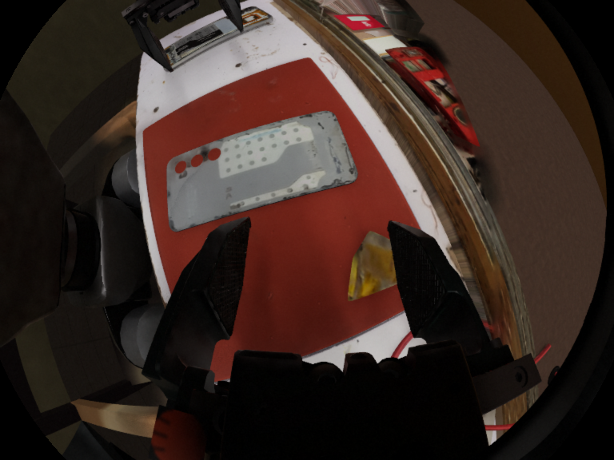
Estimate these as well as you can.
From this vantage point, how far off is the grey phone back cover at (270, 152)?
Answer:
about 17.8 cm
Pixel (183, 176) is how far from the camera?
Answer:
about 17.9 cm
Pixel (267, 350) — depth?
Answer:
about 15.0 cm
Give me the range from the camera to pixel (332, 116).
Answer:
about 18.2 cm
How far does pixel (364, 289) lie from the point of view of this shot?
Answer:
about 15.0 cm
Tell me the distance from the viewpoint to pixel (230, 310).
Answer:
about 7.3 cm
